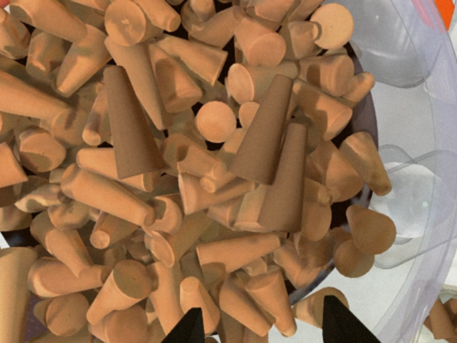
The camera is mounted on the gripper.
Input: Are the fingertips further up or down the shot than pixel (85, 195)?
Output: down
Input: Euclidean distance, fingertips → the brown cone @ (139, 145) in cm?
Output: around 7.2 centimetres
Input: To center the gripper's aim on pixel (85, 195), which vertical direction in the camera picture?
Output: up
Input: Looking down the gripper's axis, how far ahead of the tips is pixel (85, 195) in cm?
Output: around 5.2 centimetres
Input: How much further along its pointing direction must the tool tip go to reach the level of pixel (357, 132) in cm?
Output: around 8.5 centimetres
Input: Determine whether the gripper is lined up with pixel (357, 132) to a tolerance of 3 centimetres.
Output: no
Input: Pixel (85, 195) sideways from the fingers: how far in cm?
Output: 6.9 centimetres to the left
